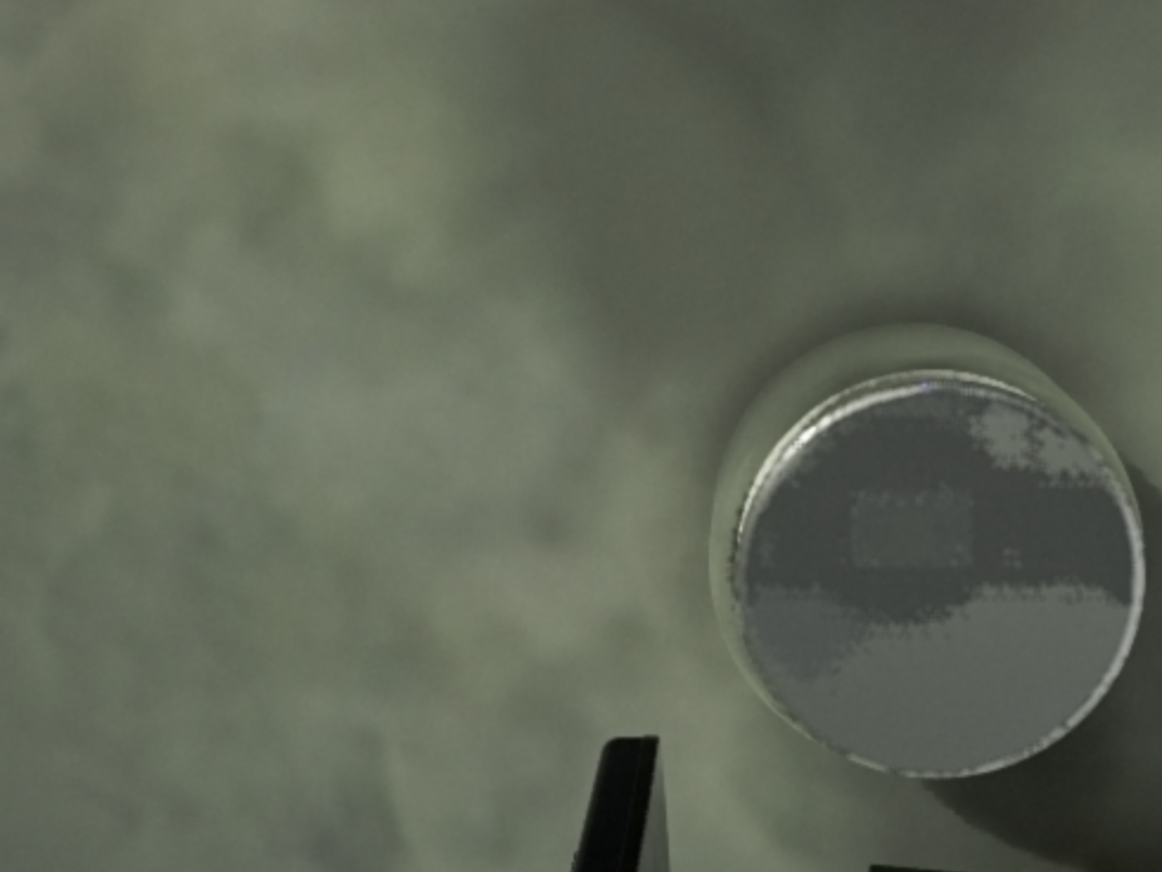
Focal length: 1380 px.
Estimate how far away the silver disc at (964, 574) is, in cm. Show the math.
Physical size: about 6.3 cm
Endpoints: (735, 574), (1145, 574)
Apparent size = 1145 - 735 = 410 px
Distance = focal length * physical size / apparent size = 1380 * 6.3 / 410 = 21.2 cm
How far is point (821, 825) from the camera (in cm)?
29.0
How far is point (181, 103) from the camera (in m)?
0.255
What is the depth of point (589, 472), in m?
0.272
